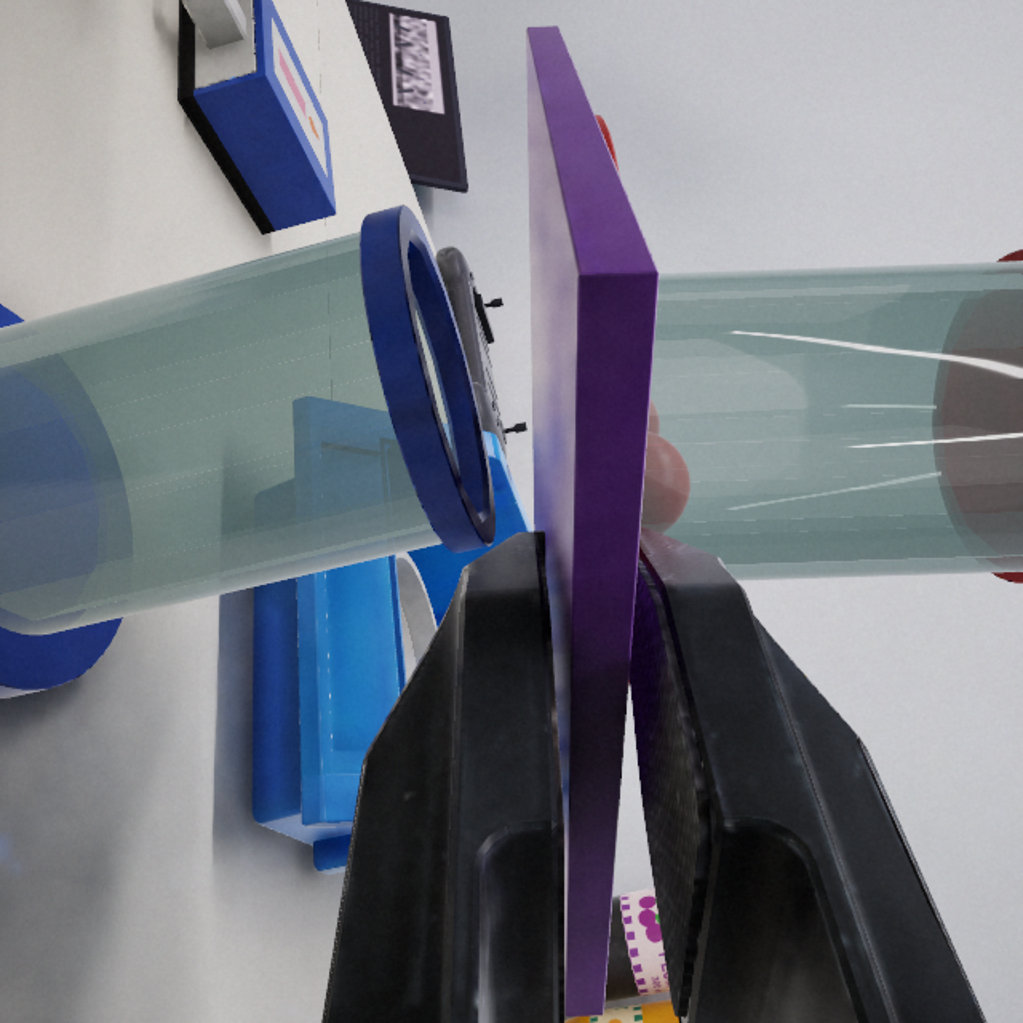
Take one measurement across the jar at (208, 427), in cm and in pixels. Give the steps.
Actual span ≈ 4.8 cm
Opposite edges: (172, 281), (248, 588)
Apparent span = √((248 - 172)² + (588 - 281)²) = 316 px
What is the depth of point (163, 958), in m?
0.176
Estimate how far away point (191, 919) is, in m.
0.188
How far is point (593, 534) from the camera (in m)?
0.065
